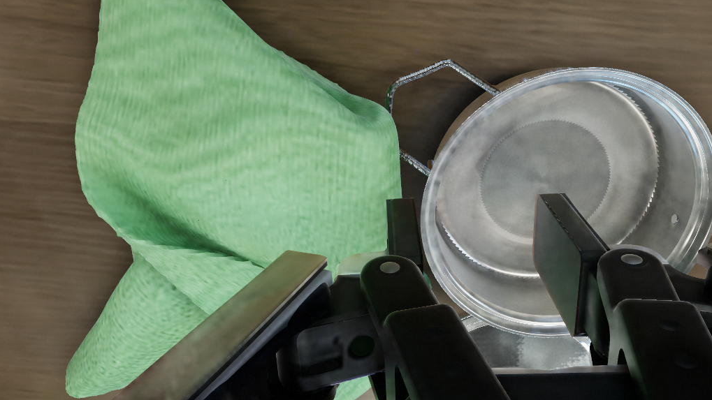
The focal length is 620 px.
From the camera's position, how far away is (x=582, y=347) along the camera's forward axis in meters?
0.26

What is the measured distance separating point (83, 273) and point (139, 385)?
0.595ft

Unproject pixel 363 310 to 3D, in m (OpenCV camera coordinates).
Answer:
(0.002, 0.022, 0.122)

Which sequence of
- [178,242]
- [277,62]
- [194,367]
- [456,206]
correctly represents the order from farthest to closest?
1. [456,206]
2. [178,242]
3. [277,62]
4. [194,367]

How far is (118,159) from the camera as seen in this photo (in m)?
0.19

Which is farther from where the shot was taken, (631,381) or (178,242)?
(178,242)

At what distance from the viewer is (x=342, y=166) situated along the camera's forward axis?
170 mm

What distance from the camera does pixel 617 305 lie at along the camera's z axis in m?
0.10

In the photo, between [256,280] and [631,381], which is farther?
[256,280]

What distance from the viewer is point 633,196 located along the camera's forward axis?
235 mm

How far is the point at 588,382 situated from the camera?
0.09 meters

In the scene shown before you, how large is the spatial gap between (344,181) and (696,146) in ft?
0.38

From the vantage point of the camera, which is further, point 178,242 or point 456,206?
point 456,206

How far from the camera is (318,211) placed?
185 millimetres

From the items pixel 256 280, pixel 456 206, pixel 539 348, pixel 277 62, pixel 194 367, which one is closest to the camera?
pixel 194 367

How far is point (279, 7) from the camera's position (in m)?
0.21

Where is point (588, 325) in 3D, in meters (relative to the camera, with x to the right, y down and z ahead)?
(0.051, 0.027, 0.134)

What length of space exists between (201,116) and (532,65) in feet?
0.38

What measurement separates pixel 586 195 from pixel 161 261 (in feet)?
0.51

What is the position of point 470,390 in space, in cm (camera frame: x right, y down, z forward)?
(1.5, 2.6, 8.3)

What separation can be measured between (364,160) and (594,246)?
63 mm

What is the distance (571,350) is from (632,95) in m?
0.11

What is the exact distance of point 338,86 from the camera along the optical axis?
0.701 ft
